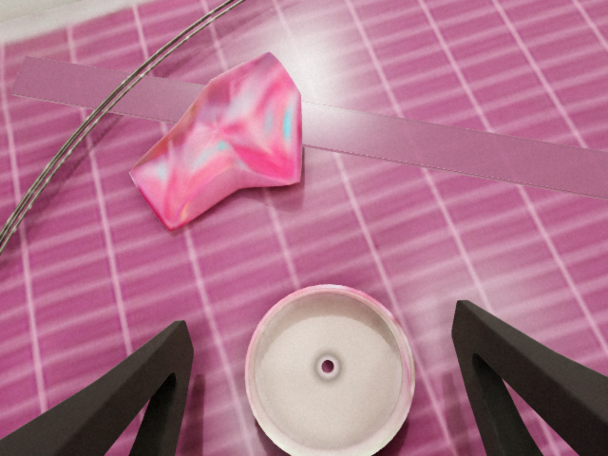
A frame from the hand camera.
**How far are pixel (381,40) and the clear ruler @ (378,141) from each other? In inches, please.**
2.1

**Depth to the shallow round container @ (359,336), please. In inches, please.**
5.1

**Report the depth value at pixel (469,237). In inches, please.**
5.6

**Check: the clear ruler @ (378,141) nearer than 3 in to camera? Write 1 for yes and 0 for no.**
0

**I'm trying to figure out if pixel (425,30) or the crumpled pink material @ (252,130) is closer to the camera. Which?**
crumpled pink material @ (252,130)

**What is the true 3D distance from the crumpled pink material @ (252,130) to the shallow round container @ (359,336)? In inches, please.**
3.2

